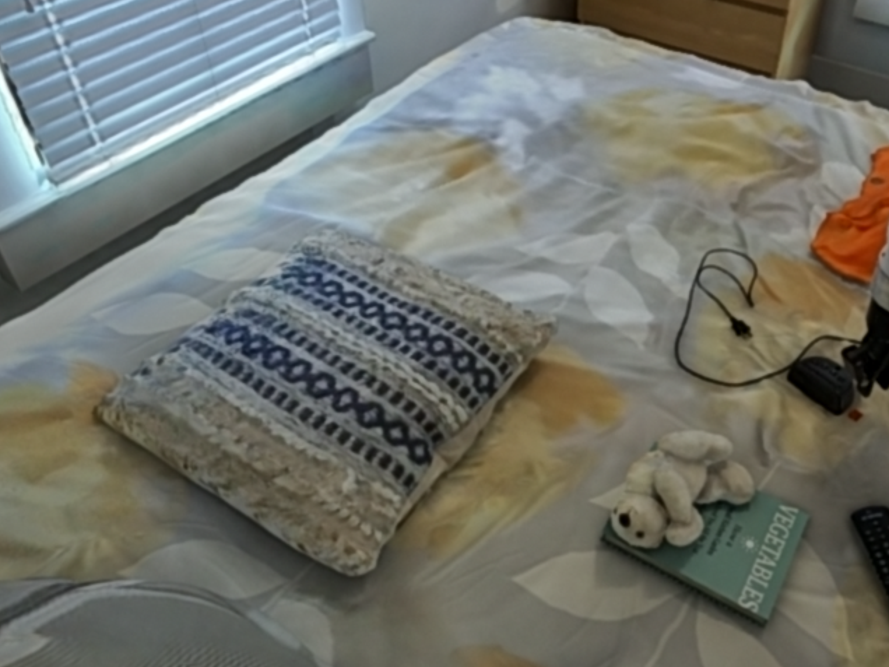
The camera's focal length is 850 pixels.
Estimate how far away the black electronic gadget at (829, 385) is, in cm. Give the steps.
Physical size ≈ 9.9 cm
Edges: (795, 362), (853, 401)
Size in pixels = √((853 − 795)² + (401 − 362)²) = 70 px
Depth = focal length × physical size / size in pixels = 850 × 9.9 / 70 = 120.2 cm
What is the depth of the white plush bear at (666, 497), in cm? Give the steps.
Physical size ≈ 18.3 cm
Edges: (616, 534), (732, 450)
Size in pixels = √((732 − 616)² + (534 − 450)²) = 143 px
Depth = focal length × physical size / size in pixels = 850 × 18.3 / 143 = 108.8 cm
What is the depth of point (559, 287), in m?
1.477
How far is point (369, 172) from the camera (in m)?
1.722
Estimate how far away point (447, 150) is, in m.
1.791
